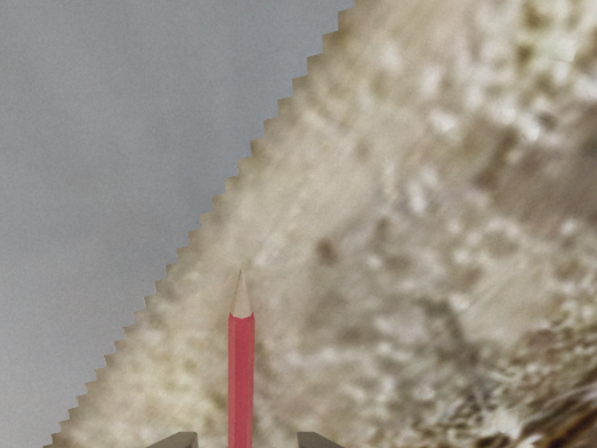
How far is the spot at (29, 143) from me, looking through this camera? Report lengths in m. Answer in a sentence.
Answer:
The spot at (29, 143) sits 0.16 meters from the camera.
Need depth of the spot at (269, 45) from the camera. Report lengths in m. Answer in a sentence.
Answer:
Relative to the camera, the spot at (269, 45) sits at a depth of 0.15 meters.
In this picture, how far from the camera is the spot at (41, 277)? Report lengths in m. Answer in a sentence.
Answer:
From where the picture was taken, the spot at (41, 277) is about 0.18 meters away.
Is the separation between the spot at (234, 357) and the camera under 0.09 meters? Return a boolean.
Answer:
False
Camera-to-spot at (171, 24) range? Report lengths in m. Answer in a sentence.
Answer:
Along the camera's viewing axis, the spot at (171, 24) is 0.15 meters out.
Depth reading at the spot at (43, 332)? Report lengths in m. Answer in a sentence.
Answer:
The distance from the camera to the spot at (43, 332) is 0.19 meters.
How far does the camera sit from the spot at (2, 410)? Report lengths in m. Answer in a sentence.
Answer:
The camera sees the spot at (2, 410) at a depth of 0.20 meters.
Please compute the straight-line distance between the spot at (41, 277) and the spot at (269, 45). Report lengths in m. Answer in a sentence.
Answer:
The distance of the spot at (41, 277) from the spot at (269, 45) is about 0.07 meters.
